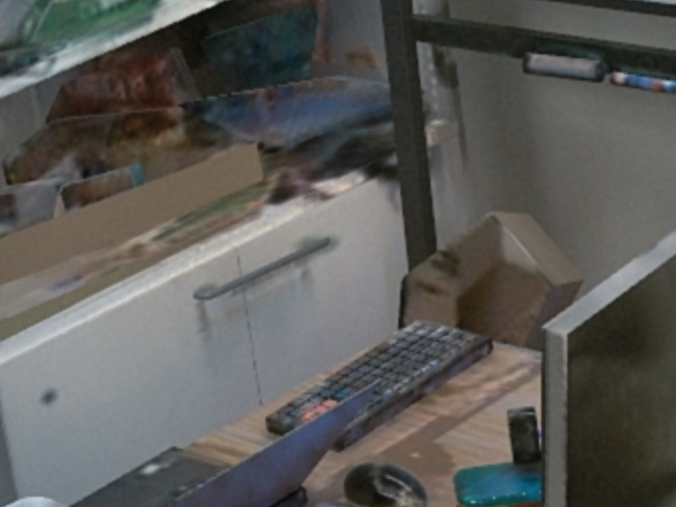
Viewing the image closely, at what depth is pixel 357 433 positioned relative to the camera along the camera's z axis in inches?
156.20

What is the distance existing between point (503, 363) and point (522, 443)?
51.8 centimetres

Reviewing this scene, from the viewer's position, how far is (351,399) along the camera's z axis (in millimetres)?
3686

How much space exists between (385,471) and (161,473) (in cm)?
27.6

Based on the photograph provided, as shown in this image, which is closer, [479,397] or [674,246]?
[674,246]

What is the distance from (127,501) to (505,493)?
0.49 meters

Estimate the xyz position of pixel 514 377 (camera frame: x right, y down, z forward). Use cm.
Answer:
(20.5, 14.4, 407.6)

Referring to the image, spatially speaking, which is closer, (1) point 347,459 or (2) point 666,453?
(2) point 666,453

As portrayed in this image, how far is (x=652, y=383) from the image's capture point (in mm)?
3125

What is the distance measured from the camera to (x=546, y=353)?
3041mm

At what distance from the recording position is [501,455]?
12.748 ft

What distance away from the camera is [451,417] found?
4.00m

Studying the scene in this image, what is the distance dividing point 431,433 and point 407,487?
20.0 centimetres

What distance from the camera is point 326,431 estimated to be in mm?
3722

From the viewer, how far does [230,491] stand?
3.62 metres

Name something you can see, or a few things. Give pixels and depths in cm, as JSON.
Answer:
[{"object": "black computer mouse", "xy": [407, 489], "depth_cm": 377.0}]

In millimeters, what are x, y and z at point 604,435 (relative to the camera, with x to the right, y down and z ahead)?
(236, 161, 3098)
